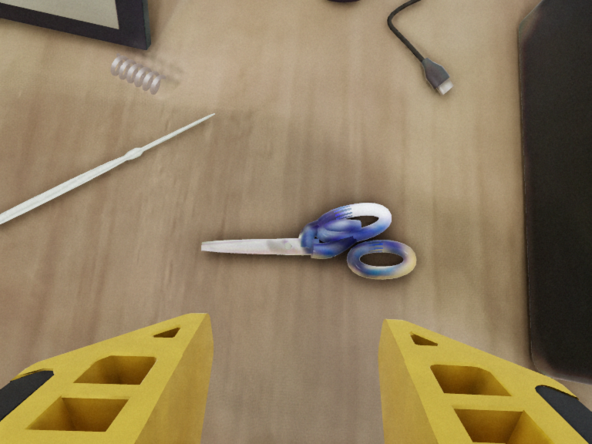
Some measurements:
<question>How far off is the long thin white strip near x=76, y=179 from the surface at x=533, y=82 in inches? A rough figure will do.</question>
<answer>13</answer>
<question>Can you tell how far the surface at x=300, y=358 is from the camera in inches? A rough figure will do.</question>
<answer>9</answer>
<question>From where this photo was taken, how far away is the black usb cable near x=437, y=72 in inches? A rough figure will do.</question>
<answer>11</answer>
